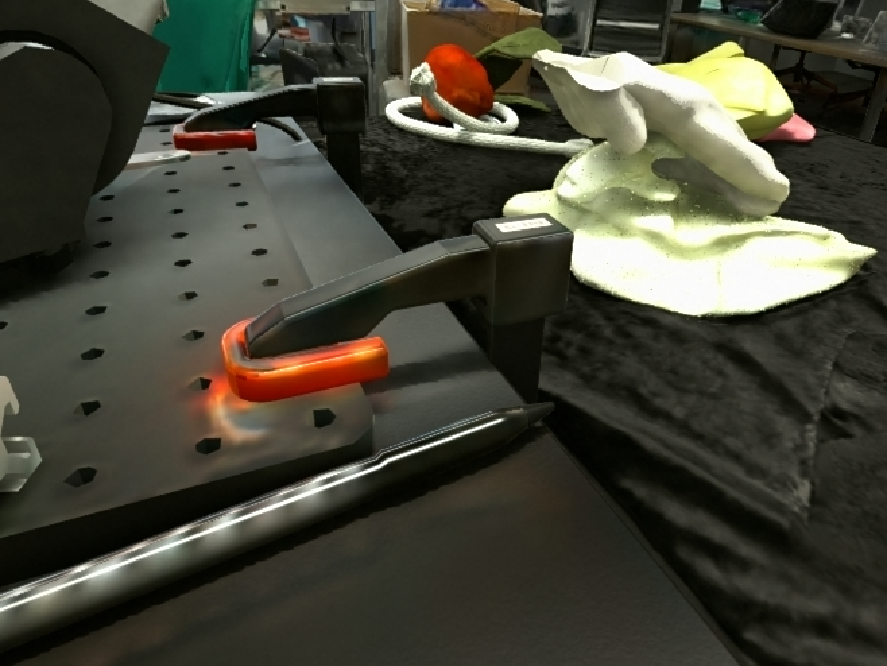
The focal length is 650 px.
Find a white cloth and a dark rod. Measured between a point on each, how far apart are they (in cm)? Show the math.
White cloth: at (724, 150), depth ≈ 38.3 cm
Dark rod: at (66, 604), depth ≈ 11.8 cm
Offset across the image ≈ 25.9 cm
Depth offset = 38.3 − 11.8 = 26.5 cm
Straight-line distance = √(offset across the image² + depth offset²) = √(25.9² + 26.5²) = 37.1 cm
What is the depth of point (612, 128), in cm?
37.8
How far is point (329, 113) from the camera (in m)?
0.35
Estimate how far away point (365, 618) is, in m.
0.13
